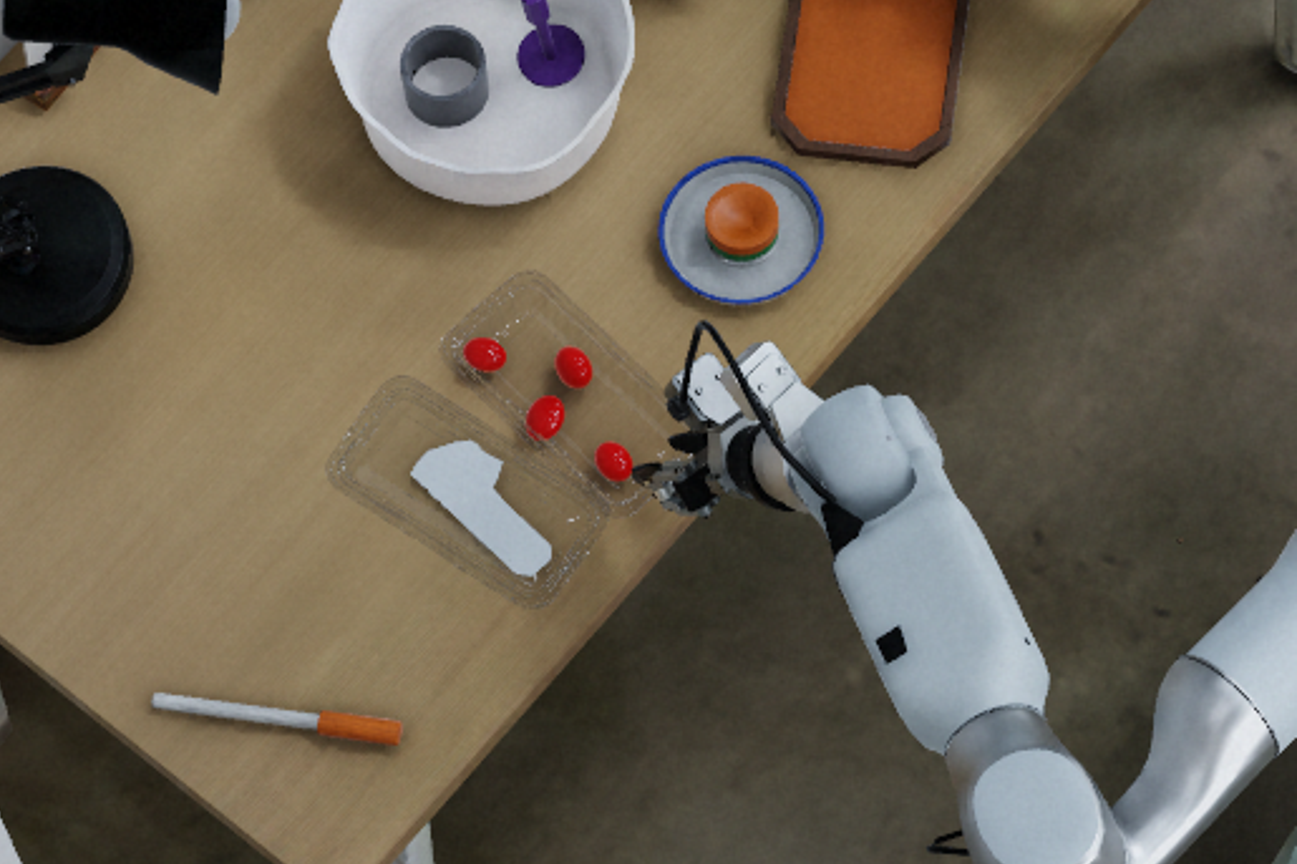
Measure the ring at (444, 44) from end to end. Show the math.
Real span: about 7.9 cm
Opposite edges: (444, 25), (444, 127)
Span in the image = 127 - 25 = 102 px
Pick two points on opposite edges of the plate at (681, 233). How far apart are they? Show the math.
Real span: about 12.1 cm
Opposite edges: (686, 284), (796, 173)
Span in the image = sqrt((796 - 686)^2 + (284 - 173)^2) = 156 px
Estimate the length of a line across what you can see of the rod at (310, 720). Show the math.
Real span: about 18.5 cm
Opposite edges: (154, 698), (400, 733)
Span in the image = sqrt((400 - 154)^2 + (733 - 698)^2) = 248 px
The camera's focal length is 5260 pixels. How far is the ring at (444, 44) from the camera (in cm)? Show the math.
Distance from the camera = focal length * real span / span in the image = 5260 * 7.9 / 102 = 407.4 cm
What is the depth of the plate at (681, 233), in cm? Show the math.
Distance from the camera = focal length * real span / span in the image = 5260 * 12.1 / 156 = 408.0 cm
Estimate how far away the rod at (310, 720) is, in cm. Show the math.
Distance from the camera = focal length * real span / span in the image = 5260 * 18.5 / 248 = 392.4 cm
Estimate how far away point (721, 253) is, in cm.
397.7
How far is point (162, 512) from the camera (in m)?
3.930
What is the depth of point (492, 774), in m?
4.598
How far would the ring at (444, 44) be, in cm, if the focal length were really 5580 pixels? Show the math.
Distance from the camera = focal length * real span / span in the image = 5580 * 7.9 / 102 = 432.2 cm
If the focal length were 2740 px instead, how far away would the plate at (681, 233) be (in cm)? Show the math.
Distance from the camera = focal length * real span / span in the image = 2740 * 12.1 / 156 = 212.5 cm
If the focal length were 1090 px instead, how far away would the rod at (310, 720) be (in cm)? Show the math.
Distance from the camera = focal length * real span / span in the image = 1090 * 18.5 / 248 = 81.3 cm
